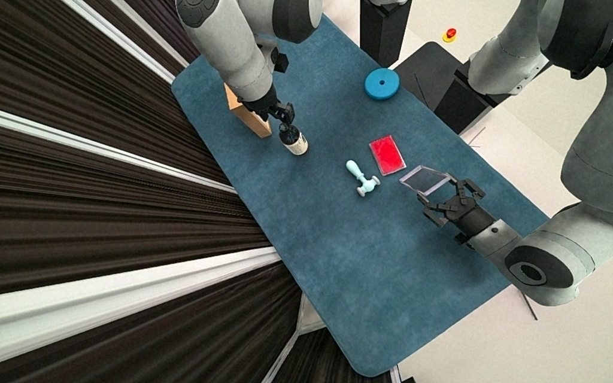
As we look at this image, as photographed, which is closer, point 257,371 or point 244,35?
point 244,35

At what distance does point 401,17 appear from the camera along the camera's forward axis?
903 mm

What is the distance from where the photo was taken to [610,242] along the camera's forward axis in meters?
0.378

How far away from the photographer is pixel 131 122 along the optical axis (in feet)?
2.507

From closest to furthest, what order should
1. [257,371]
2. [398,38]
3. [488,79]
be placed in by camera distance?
[488,79] < [257,371] < [398,38]

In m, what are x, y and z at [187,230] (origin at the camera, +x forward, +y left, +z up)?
(0.522, 0.279, -0.092)

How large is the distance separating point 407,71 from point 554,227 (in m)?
1.242

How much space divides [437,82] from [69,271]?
1.649 m

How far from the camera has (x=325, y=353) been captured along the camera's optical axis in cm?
89.7

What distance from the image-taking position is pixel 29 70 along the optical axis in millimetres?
530

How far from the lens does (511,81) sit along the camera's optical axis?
24.94 inches

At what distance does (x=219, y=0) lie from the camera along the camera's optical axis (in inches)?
11.17

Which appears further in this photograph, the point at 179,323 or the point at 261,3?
the point at 179,323

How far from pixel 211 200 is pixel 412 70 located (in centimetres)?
135.7

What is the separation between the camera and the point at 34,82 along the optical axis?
53.2cm

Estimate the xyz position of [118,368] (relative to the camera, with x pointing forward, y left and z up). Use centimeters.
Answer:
(29.1, 24.6, -23.1)

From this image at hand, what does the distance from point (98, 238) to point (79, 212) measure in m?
0.071

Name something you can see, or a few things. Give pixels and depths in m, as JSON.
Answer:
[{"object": "toy hammer", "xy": [366, 184], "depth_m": 0.715}, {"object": "blue disc", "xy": [384, 76], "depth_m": 0.783}, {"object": "red flat case", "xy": [382, 152], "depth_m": 0.746}, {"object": "dark bottle", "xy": [300, 143], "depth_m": 0.720}]
